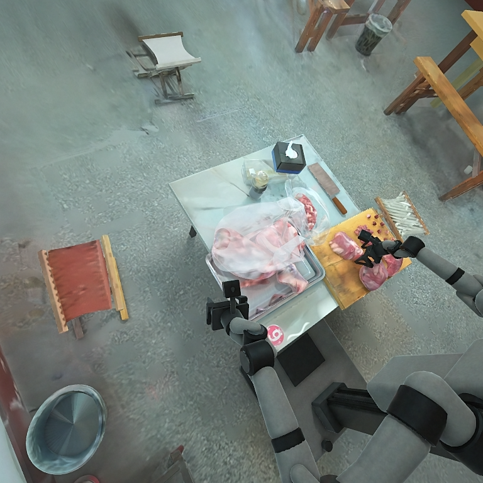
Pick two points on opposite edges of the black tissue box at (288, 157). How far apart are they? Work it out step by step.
True size: about 14.5 cm
Opposite edges: (272, 156), (304, 159)
Apparent size = sqrt((304 - 272)^2 + (159 - 156)^2) = 32 px
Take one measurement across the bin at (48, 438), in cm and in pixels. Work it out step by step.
True size: about 23.3 cm
Opposite edges: (38, 410), (96, 449)
Apparent size = sqrt((96 - 38)^2 + (449 - 410)^2) = 70 px
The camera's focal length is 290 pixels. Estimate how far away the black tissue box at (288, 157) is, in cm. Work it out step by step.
Depth = focal length * true size / apparent size = 290 * 14.5 / 32 = 131.4 cm
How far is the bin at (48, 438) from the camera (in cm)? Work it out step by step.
Depth = focal length * true size / apparent size = 290 * 23.3 / 70 = 96.5 cm
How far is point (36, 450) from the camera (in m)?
0.945
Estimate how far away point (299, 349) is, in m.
1.354
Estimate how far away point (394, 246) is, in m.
1.102
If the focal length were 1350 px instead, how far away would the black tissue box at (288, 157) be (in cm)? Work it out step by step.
Depth = focal length * true size / apparent size = 1350 * 14.5 / 32 = 611.7 cm
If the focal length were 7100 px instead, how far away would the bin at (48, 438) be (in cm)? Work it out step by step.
Depth = focal length * true size / apparent size = 7100 * 23.3 / 70 = 2363.3 cm
